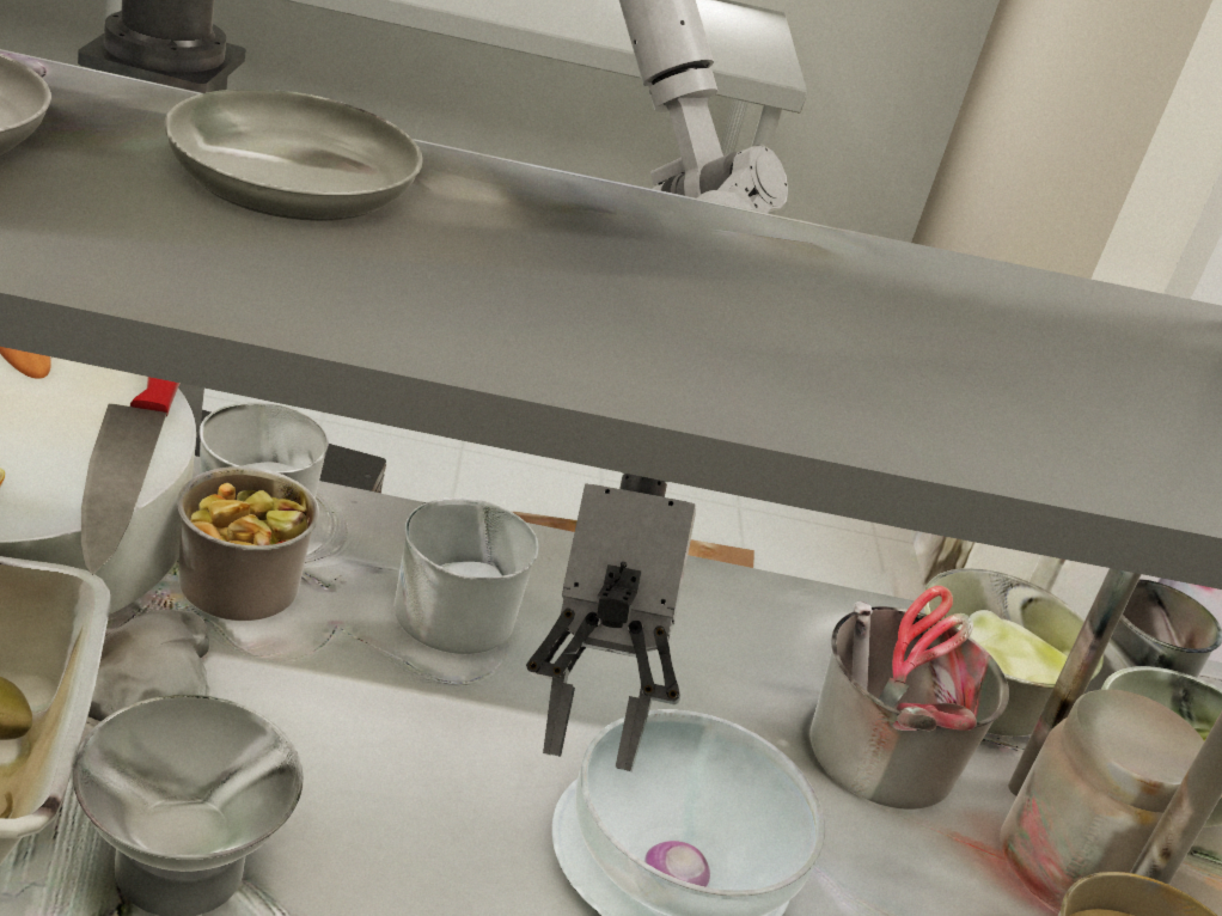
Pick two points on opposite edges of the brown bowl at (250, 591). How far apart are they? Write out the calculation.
Real size ≈ 14.4 cm
Opposite edges: (248, 466), (248, 620)
Size in the image = 620 − 466 = 154 px
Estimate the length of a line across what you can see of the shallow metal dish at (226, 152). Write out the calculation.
Real size ≈ 16.6 cm
Opposite edges: (167, 137), (417, 173)
Size in the image = √((417 − 167)² + (173 − 137)²) = 253 px
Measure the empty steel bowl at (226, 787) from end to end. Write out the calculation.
Real size ≈ 15.6 cm
Opposite edges: (73, 783), (302, 783)
Size in the image = 302 − 73 = 229 px
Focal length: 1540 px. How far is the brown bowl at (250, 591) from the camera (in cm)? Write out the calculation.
Distance = focal length × real size ÷ size in the image = 1540 × 14.4 ÷ 154 = 144.0 cm
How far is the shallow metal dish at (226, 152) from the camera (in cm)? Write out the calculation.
Distance = focal length × real size ÷ size in the image = 1540 × 16.6 ÷ 253 = 101.0 cm
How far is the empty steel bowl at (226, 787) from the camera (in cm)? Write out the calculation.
Distance = focal length × real size ÷ size in the image = 1540 × 15.6 ÷ 229 = 104.9 cm
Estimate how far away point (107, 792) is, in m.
1.09
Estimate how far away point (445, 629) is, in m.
1.38
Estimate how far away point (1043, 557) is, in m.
2.95
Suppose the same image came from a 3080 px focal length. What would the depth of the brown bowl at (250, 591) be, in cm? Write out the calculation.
Distance = focal length × real size ÷ size in the image = 3080 × 14.4 ÷ 154 = 288.0 cm
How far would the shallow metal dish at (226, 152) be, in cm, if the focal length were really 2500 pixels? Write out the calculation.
Distance = focal length × real size ÷ size in the image = 2500 × 16.6 ÷ 253 = 164.0 cm
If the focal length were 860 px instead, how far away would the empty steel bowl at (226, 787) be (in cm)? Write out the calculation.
Distance = focal length × real size ÷ size in the image = 860 × 15.6 ÷ 229 = 58.6 cm
